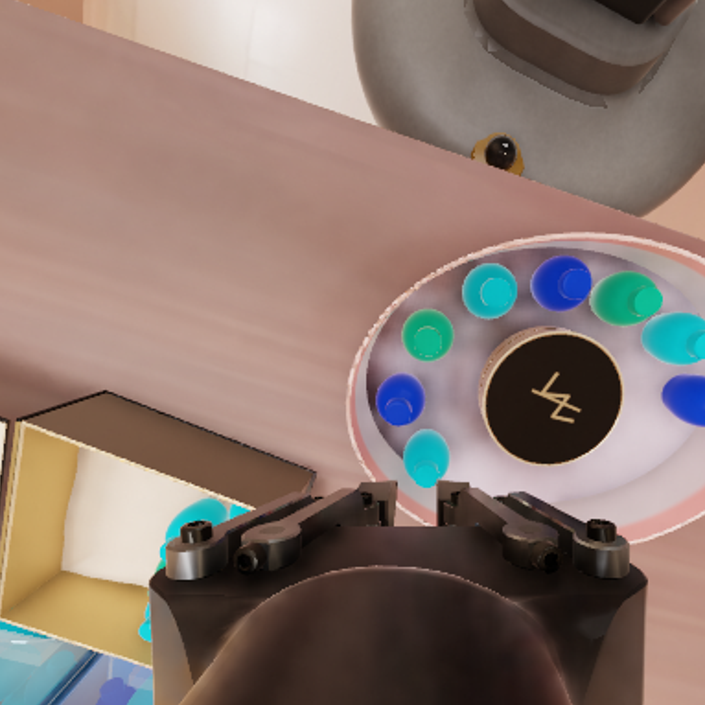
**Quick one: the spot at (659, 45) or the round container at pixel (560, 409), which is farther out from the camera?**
spot at (659, 45)

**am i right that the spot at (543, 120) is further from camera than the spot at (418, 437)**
yes

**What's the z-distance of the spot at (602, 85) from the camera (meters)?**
0.497

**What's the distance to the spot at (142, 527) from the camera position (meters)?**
0.276

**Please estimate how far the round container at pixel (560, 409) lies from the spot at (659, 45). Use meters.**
0.499

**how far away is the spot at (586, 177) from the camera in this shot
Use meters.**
0.543

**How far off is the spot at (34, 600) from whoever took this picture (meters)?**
0.262

